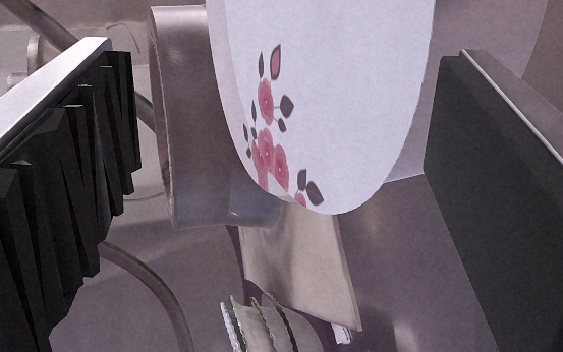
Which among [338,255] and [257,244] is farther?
[257,244]

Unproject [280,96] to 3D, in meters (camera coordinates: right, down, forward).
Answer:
(0.000, -0.035, 0.246)

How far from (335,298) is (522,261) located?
0.34 meters

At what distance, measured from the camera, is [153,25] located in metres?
0.46

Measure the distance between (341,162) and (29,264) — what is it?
0.15 m

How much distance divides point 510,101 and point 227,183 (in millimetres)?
402

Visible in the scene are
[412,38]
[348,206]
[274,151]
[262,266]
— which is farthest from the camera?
[262,266]

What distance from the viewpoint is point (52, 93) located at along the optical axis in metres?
0.06

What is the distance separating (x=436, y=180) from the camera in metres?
0.08

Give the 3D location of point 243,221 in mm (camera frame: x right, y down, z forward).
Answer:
(-34, 40, 505)

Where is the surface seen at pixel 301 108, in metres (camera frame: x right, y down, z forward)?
(0.008, -0.027, 0.226)

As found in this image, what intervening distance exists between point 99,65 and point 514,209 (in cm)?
5.2

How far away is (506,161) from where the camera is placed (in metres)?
0.06

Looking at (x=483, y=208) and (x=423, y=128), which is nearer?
(x=483, y=208)

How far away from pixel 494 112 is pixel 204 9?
450 millimetres

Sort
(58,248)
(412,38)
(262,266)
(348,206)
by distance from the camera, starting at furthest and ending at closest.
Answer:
(262,266)
(348,206)
(412,38)
(58,248)

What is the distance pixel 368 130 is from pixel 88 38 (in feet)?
0.36

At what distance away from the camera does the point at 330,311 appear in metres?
0.39

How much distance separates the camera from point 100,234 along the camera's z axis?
7.2cm

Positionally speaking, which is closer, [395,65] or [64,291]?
[64,291]

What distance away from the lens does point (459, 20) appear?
0.626 ft

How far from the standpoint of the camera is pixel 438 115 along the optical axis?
0.08 m

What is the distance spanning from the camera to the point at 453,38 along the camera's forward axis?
0.19 meters
